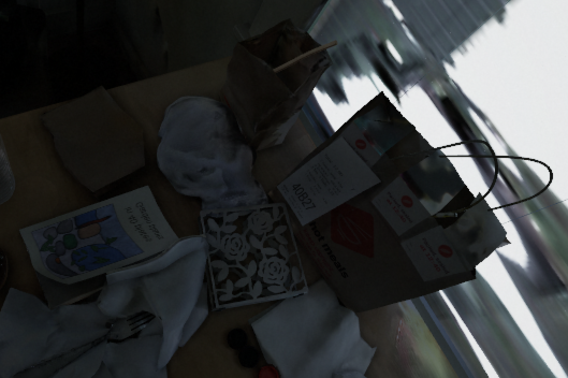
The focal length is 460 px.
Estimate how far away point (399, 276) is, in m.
0.651
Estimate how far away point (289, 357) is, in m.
0.720
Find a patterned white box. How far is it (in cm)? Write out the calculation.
Location: (222, 263)
Endpoints: (245, 206), (259, 302)
Span in pixels = √((259 - 245)² + (302 - 206)²) = 97 px
Physical span ≈ 15.9 cm
Depth = focal length × physical span / span in pixels = 460 × 15.9 / 97 = 75.4 cm
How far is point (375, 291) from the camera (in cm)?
70.5
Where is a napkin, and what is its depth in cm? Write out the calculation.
Location: (302, 345)
Endpoints: (271, 366), (356, 316)
Span in pixels = √((356 - 271)² + (366 - 316)²) = 99 px
Physical span ≈ 16.5 cm
Depth = focal length × physical span / span in pixels = 460 × 16.5 / 99 = 76.7 cm
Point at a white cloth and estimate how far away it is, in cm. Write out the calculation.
Location: (215, 169)
Endpoints: (190, 95), (219, 208)
Span in pixels = √((219 - 190)² + (208 - 95)²) = 117 px
Physical span ≈ 20.9 cm
Depth = focal length × physical span / span in pixels = 460 × 20.9 / 117 = 82.2 cm
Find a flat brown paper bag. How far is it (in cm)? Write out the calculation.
Location: (84, 133)
Endpoints: (61, 160), (136, 123)
Span in pixels = √((136 - 61)² + (160 - 123)²) = 84 px
Physical span ≈ 13.7 cm
Depth = focal length × physical span / span in pixels = 460 × 13.7 / 84 = 75.0 cm
